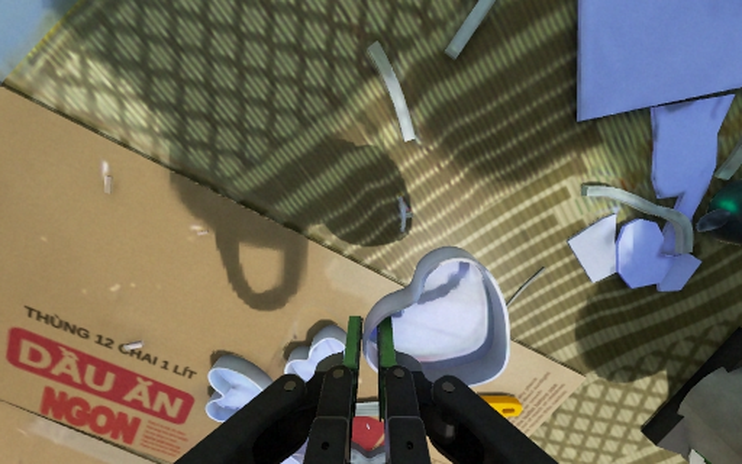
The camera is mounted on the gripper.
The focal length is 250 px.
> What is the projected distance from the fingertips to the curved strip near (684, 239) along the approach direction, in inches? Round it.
Around 4 in forward.
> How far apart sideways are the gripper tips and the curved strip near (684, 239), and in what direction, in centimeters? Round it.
Roughly 30 cm right for the curved strip near (684, 239).
